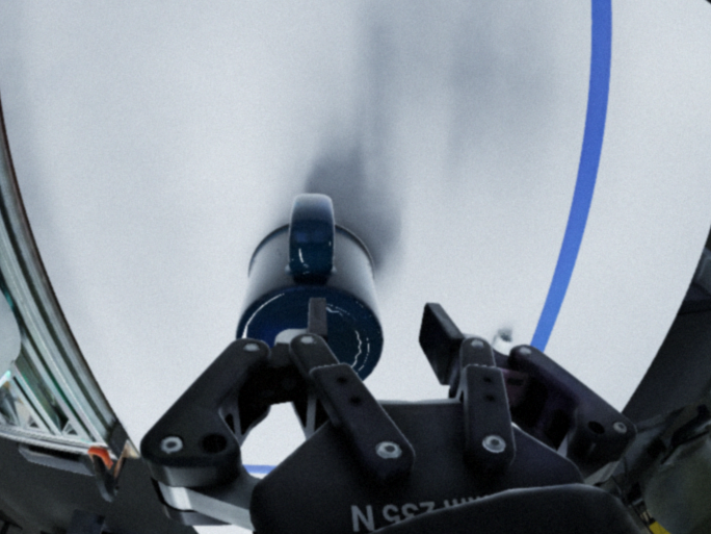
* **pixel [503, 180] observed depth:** 27.7cm
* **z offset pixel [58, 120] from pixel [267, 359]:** 9.9cm
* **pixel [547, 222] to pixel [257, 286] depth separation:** 8.0cm
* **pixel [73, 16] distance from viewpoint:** 17.5cm
